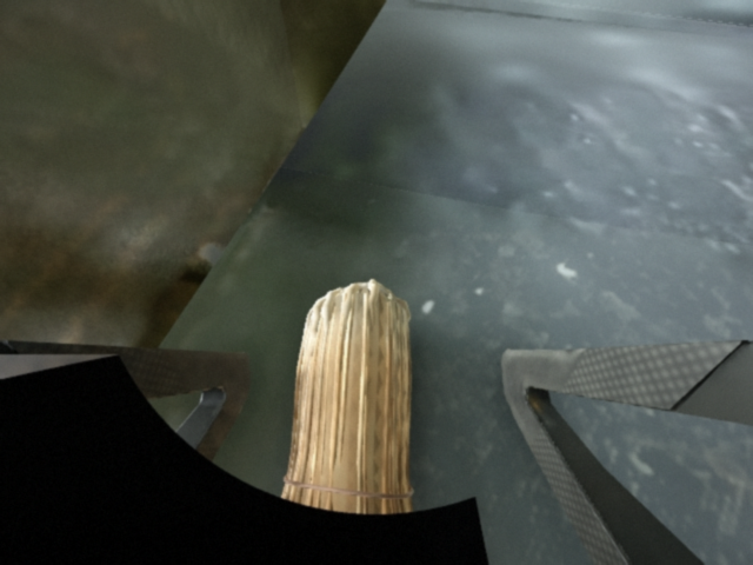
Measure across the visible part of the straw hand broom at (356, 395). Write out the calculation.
True span ≈ 3.6 cm
Edges: (295, 392), (410, 399)
Apparent span = √((410 - 295)² + (399 - 392)²) = 115 px
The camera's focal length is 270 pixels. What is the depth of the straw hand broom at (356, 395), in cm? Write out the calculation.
Distance = focal length · true span / apparent span = 270 · 3.6 / 115 = 8.5 cm
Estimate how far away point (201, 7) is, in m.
0.269
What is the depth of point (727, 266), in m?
0.143
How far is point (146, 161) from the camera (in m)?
0.246
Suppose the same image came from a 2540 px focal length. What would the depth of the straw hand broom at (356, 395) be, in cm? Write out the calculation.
Distance = focal length · true span / apparent span = 2540 · 3.6 / 115 = 79.5 cm
